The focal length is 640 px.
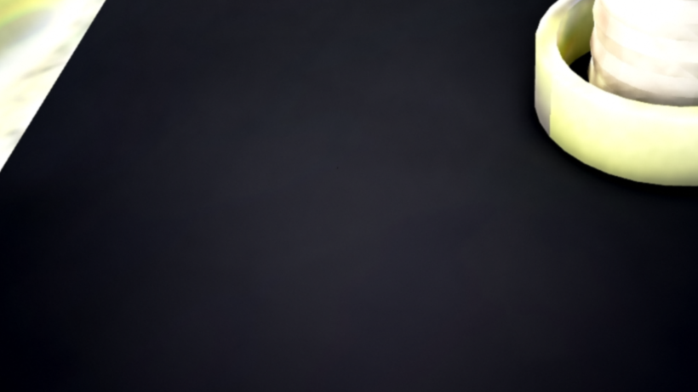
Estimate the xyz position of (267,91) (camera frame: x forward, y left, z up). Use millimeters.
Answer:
(315, 40, 52)

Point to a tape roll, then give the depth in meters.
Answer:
(580, 122), 0.231 meters

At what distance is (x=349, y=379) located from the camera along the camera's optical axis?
0.657 ft

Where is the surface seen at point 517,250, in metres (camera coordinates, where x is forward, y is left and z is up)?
(0.222, -0.058, -0.019)

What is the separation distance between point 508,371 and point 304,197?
107mm

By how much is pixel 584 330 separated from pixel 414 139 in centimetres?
10.8

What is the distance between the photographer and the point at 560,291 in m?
0.207

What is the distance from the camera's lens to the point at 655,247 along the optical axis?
0.212 meters

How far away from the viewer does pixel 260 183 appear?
0.270 metres

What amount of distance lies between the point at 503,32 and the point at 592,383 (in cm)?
18.4

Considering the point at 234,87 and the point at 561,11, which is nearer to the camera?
the point at 561,11

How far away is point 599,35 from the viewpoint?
0.234 metres

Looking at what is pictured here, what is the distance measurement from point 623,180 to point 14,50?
0.364 meters

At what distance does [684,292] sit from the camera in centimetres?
19.9

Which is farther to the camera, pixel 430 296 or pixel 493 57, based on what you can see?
pixel 493 57

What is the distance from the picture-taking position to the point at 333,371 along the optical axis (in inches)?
8.01

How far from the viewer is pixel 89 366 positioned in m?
0.223

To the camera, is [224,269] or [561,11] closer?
[224,269]
